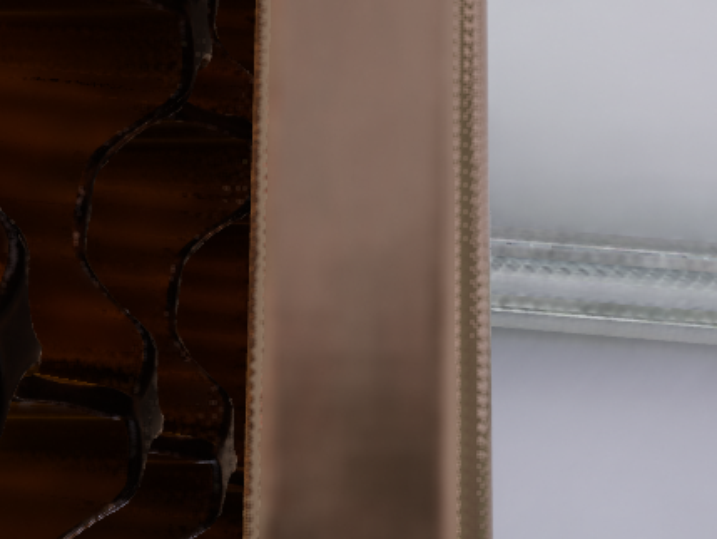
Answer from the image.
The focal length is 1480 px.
### I'd like the distance from the camera to the point at (269, 345). Answer in a sentence.
Relative to the camera, the point at (269, 345) sits at a depth of 7 cm.

### Which sits in front relative to the camera, the point at (166, 509) or the point at (348, 39)? Answer in a sentence.
Of the point at (166, 509) and the point at (348, 39), the lower depth value goes to the point at (348, 39).

### Which object has the greater depth, the point at (109, 446) or the point at (355, 295)? Answer in a sentence.
Comparing the point at (109, 446) with the point at (355, 295), the object at greater depth is the point at (109, 446).

### How far off is the point at (512, 243) from whoever took this picture? Answer in a sentence.
Looking through the camera, the point at (512, 243) is about 57 cm away.

### The point at (109, 446) and the point at (355, 295): distance? Answer in a sentence.
distance from the point at (109, 446) to the point at (355, 295) is roughly 9 cm

### What's the as-the-crow-flies distance from the point at (166, 509) to the point at (609, 390)? Answer in a sentence.
Between the point at (166, 509) and the point at (609, 390), the distance is 39 cm.

### From where this photo was taken, how far away is the point at (609, 390)? Answer in a sentence.
The camera is separated from the point at (609, 390) by 57 cm.

